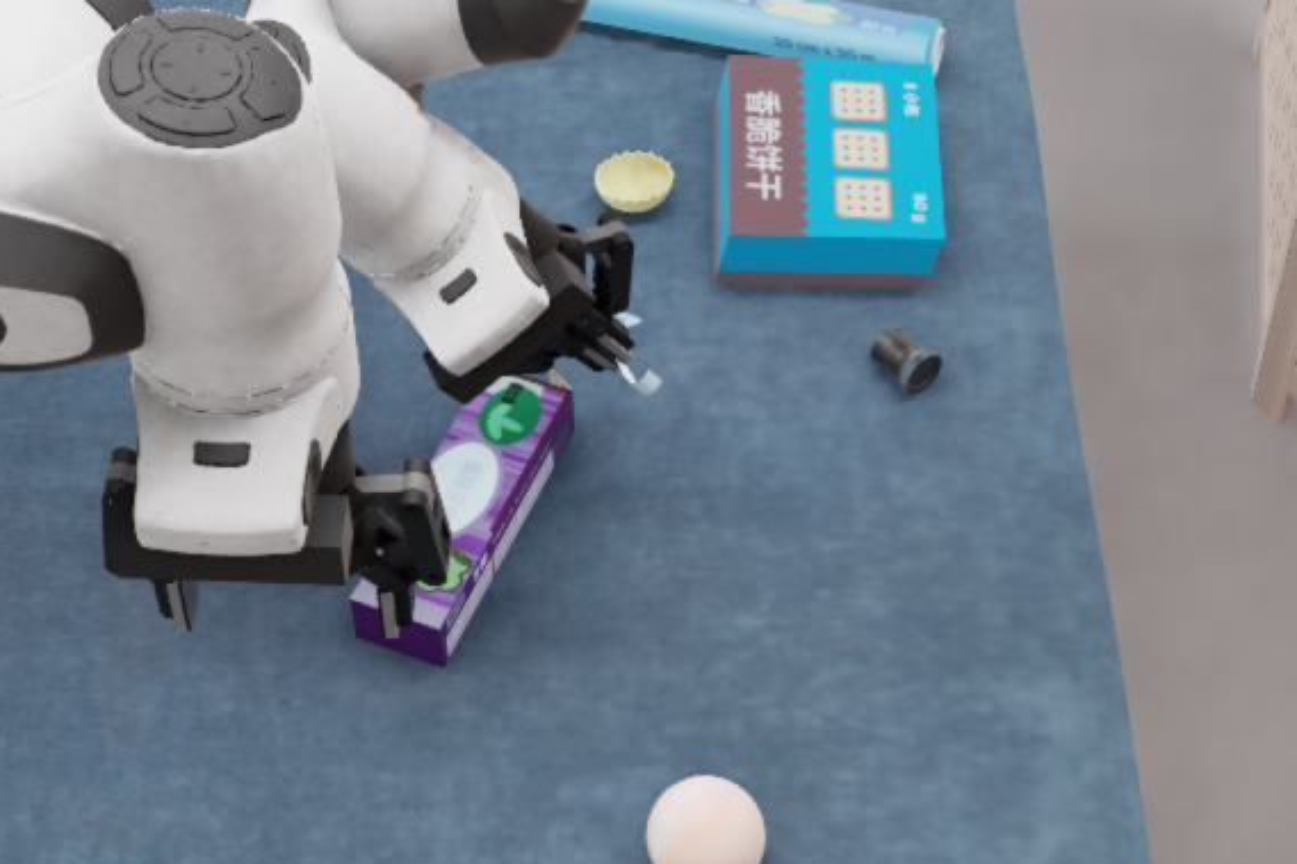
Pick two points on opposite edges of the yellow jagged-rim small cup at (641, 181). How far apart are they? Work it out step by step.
Actual size ≈ 5.0 cm
Endpoints: (595, 181), (672, 181)
Size in pixels = 672 - 595 = 77 px
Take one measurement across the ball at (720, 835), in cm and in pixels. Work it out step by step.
Actual size ≈ 6.1 cm
Endpoints: (647, 835), (765, 835)
Size in pixels = 765 - 647 = 118 px
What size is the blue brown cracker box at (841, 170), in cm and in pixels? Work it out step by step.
Actual size ≈ 14.7 cm
Endpoints: (714, 170), (941, 170)
Size in pixels = 941 - 714 = 227 px
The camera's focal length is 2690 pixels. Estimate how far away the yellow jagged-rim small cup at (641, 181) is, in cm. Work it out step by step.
Depth = focal length * actual size / size in pixels = 2690 * 5.0 / 77 = 174.7 cm
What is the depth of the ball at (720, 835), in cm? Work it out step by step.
Depth = focal length * actual size / size in pixels = 2690 * 6.1 / 118 = 139.1 cm
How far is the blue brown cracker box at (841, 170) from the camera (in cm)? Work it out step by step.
Depth = focal length * actual size / size in pixels = 2690 * 14.7 / 227 = 174.2 cm
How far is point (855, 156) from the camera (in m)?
1.705
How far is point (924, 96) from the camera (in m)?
1.737
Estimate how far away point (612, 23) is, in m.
1.852
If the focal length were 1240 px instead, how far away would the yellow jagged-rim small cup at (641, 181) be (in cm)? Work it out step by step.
Depth = focal length * actual size / size in pixels = 1240 * 5.0 / 77 = 80.5 cm
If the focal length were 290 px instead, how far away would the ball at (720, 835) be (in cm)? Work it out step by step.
Depth = focal length * actual size / size in pixels = 290 * 6.1 / 118 = 15.0 cm
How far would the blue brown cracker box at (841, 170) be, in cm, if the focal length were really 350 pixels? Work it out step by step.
Depth = focal length * actual size / size in pixels = 350 * 14.7 / 227 = 22.7 cm
